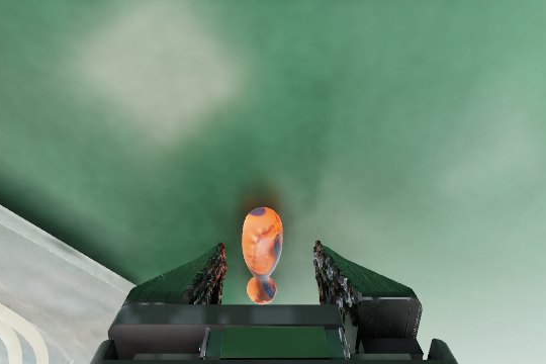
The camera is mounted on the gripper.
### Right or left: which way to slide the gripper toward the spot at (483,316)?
right

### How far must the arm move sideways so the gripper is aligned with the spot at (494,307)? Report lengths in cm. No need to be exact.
19 centimeters right

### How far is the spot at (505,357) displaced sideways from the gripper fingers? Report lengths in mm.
253 millimeters right

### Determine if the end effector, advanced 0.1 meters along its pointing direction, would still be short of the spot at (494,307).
no

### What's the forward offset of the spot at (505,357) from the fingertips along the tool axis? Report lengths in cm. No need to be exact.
10 centimeters

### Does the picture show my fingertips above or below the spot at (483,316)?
above

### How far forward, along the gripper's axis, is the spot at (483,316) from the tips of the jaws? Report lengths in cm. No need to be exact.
6 centimeters

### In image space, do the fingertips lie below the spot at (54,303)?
no

